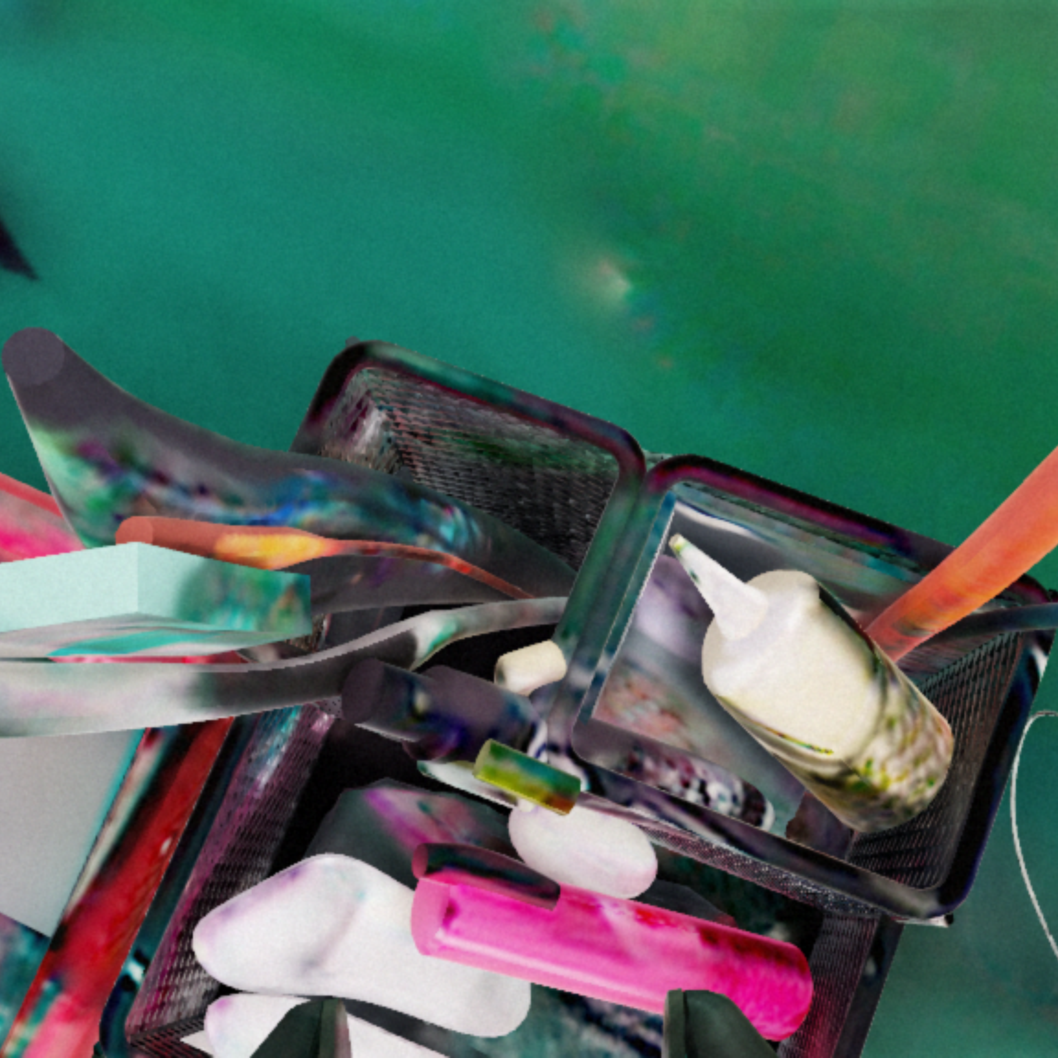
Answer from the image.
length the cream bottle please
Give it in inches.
2.0 inches
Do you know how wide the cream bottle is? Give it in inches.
0.8 inches
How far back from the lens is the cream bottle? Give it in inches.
7.9 inches
